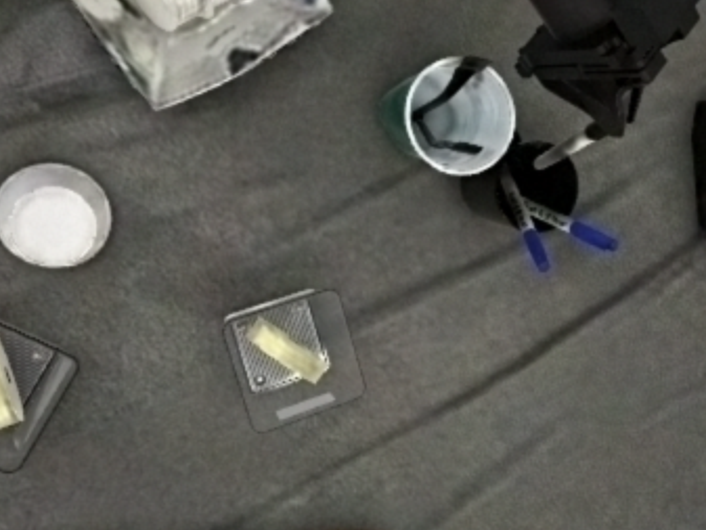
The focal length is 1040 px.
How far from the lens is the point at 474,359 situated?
3.397 ft

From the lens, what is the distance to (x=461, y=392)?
1036mm

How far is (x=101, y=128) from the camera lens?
92.4 cm

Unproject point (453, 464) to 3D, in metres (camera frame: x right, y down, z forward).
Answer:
(0.102, 0.200, 1.043)

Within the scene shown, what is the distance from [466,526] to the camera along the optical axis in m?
1.05

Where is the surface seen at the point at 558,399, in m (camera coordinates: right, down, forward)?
(0.214, 0.140, 1.065)

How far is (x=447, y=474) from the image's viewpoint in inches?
41.04

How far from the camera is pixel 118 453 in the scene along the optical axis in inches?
37.79

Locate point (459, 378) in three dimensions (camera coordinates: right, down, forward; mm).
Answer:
(107, 113, 1034)

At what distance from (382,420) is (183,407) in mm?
186

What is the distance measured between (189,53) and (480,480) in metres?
0.50

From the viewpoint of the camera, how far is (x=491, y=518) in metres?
1.06

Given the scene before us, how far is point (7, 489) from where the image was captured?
940 mm

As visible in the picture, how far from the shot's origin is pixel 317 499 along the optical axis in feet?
3.32
